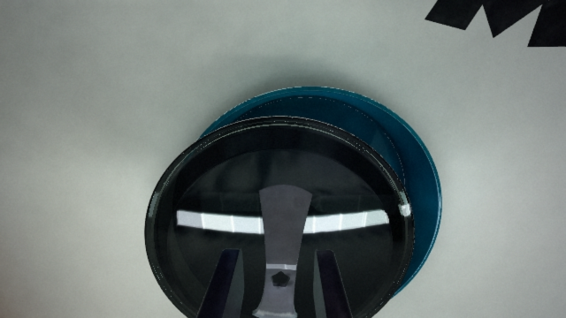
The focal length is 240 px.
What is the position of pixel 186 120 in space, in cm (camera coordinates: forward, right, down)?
(11.7, -4.6, -1.8)

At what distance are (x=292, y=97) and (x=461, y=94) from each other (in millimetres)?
79

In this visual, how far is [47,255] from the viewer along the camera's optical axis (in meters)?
0.139

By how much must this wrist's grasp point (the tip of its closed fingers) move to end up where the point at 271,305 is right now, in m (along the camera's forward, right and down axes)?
(0.002, -0.002, 0.015)

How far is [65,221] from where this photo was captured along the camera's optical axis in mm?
132

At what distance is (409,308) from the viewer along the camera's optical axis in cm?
15.1

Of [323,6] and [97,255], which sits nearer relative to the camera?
[323,6]

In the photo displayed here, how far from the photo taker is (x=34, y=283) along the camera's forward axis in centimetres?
14.4

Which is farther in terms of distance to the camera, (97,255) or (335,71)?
(97,255)

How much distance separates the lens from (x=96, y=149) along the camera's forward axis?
121mm

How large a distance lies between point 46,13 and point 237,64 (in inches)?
3.25

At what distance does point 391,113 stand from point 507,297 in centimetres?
15.2

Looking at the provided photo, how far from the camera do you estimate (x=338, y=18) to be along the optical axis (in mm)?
104

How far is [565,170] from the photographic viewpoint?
12.5 centimetres

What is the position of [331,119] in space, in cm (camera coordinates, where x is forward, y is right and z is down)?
(11.3, 2.2, -1.8)

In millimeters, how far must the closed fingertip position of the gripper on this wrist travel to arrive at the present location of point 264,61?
87

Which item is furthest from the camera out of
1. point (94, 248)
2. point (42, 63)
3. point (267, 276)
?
point (94, 248)

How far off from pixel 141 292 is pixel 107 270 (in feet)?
0.078

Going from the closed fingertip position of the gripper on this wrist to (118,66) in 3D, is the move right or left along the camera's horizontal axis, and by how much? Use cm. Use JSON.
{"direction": "left", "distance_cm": 7.2}

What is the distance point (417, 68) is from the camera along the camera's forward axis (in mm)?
110

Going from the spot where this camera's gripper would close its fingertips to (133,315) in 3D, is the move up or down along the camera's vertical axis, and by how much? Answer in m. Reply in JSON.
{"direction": "down", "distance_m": 0.056}

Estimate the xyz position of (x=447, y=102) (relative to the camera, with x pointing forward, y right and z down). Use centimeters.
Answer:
(11.5, 7.8, -2.7)

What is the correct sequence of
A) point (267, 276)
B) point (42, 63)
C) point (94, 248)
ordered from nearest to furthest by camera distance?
point (267, 276), point (42, 63), point (94, 248)

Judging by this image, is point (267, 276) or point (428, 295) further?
point (428, 295)

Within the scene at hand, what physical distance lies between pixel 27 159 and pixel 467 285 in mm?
251

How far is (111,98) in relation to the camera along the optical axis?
114 mm

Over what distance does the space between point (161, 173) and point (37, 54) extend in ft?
0.240
